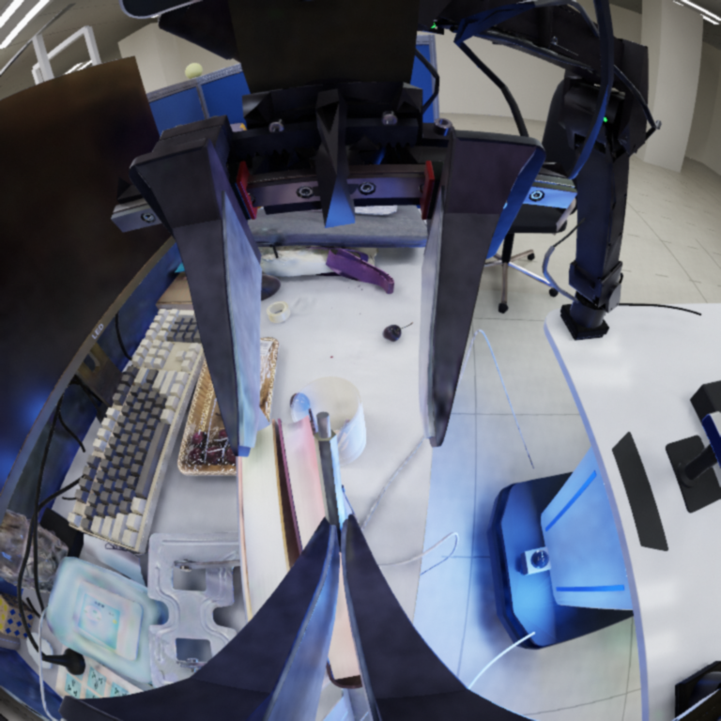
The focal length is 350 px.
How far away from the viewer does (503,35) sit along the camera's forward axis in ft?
0.438

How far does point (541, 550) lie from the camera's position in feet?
2.496

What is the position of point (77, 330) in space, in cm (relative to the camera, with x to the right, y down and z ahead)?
(-37.6, -3.9, 35.9)

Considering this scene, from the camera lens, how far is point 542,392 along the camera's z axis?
1310 millimetres

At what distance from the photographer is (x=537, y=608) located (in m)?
0.694

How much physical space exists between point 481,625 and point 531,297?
1544mm

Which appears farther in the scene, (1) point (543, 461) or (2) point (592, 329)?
(1) point (543, 461)

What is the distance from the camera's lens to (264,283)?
0.650m

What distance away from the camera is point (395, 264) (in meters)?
0.698

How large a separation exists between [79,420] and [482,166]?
690mm

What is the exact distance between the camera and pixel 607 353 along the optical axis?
48.1 centimetres

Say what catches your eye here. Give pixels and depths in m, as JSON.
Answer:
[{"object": "purple strap", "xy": [362, 268], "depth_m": 0.647}, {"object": "reading stand", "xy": [222, 554], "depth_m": 0.332}]

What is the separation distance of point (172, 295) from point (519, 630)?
1.212m

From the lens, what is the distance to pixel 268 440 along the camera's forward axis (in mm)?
191

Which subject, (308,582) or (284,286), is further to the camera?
(284,286)

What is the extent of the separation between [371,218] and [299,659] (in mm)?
743

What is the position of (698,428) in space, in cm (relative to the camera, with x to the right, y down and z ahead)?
(52.9, 10.6, 36.0)

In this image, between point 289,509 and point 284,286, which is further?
point 284,286
